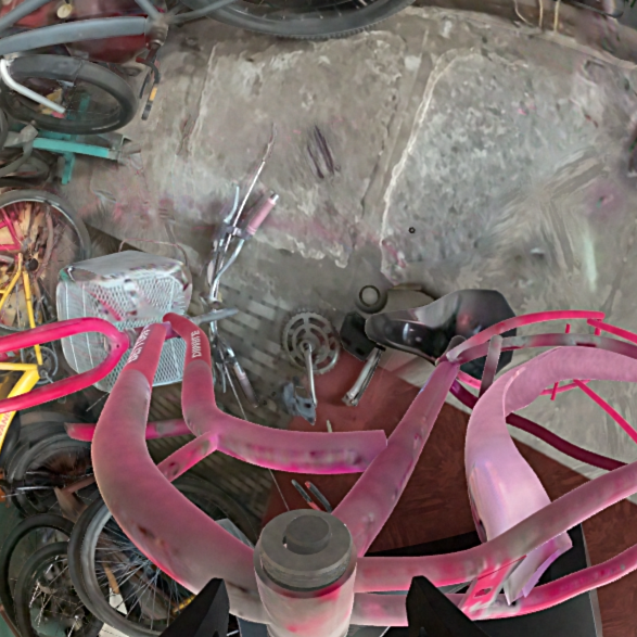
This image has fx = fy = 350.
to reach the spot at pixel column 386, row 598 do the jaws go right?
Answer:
Yes
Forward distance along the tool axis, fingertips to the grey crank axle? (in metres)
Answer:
0.032 m
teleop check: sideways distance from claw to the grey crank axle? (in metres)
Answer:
Left by 0.001 m
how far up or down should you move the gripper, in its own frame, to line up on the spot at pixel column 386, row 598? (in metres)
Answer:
Down by 0.056 m
